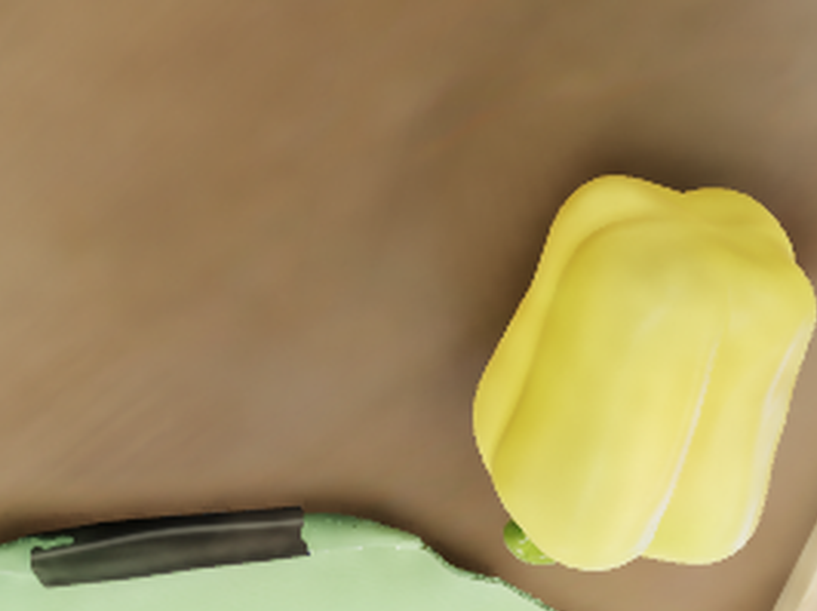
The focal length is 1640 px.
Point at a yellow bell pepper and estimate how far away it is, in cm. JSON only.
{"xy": [609, 431], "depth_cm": 24.4}
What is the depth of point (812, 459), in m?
0.313
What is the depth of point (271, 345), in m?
0.282
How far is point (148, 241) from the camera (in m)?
0.263
